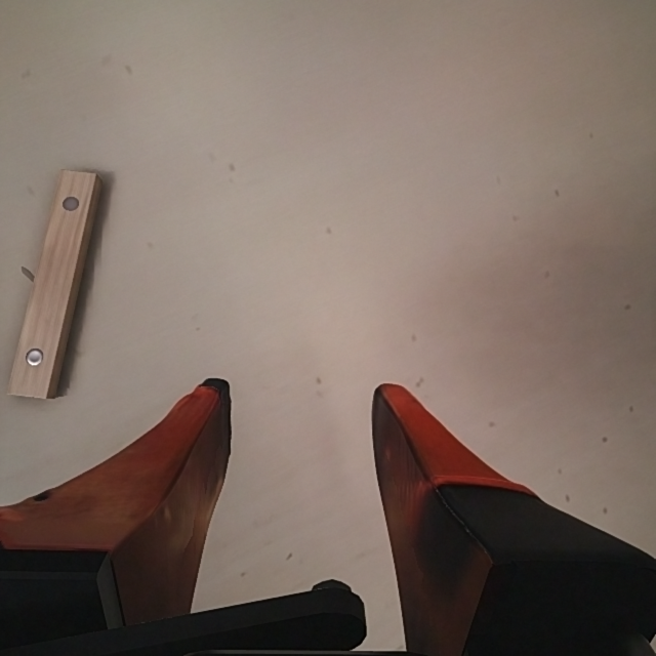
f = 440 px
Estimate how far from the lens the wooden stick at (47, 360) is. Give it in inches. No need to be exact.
8 in
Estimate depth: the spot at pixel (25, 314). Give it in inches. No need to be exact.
8 in
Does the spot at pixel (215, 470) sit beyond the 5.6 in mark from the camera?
no
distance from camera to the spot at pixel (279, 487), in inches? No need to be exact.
8 in
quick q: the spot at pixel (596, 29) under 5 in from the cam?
no
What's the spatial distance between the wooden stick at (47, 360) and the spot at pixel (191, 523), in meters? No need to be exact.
0.15 m
